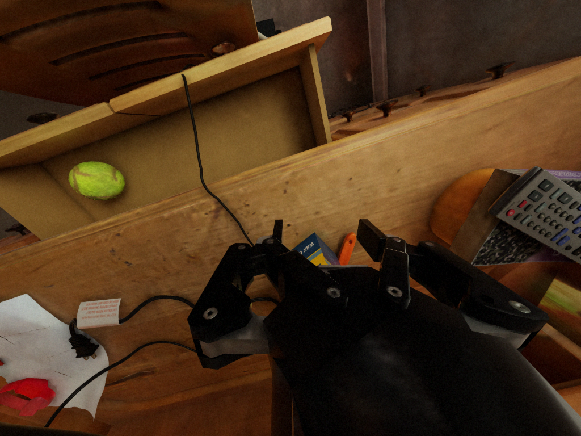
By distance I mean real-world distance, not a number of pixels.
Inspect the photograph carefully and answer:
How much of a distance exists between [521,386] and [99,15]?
1.263 ft

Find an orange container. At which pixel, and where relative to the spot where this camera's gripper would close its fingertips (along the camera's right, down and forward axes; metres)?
(453, 217), offset (0.185, -0.008, 0.056)

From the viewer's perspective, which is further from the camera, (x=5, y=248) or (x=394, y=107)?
(x=394, y=107)

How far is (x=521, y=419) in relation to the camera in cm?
2.7

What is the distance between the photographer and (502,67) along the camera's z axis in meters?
0.271

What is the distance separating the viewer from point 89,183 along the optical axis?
267 millimetres

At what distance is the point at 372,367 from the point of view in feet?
0.120

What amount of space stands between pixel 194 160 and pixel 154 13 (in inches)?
6.95

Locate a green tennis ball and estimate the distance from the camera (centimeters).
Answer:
(101, 181), 27.5 centimeters

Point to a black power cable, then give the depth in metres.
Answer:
(108,318), 0.271 metres

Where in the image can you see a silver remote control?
(552,208)

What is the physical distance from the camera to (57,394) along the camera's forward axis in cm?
37.4

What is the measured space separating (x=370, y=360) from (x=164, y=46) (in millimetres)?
387

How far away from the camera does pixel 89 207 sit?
34.3cm

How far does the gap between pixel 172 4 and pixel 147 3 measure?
0.095 feet

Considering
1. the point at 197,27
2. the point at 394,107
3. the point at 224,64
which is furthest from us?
the point at 394,107

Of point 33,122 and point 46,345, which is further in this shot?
point 46,345

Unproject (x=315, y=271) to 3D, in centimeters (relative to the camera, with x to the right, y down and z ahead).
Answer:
(1.2, 2.6, 8.5)

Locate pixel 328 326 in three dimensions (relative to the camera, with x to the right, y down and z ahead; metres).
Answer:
(0.014, 0.041, 0.066)

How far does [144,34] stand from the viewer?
22.0 cm

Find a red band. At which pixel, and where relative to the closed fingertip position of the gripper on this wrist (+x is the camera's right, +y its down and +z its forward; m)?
(34, 389), offset (-0.520, 0.321, 0.164)

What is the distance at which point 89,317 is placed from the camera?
0.271m
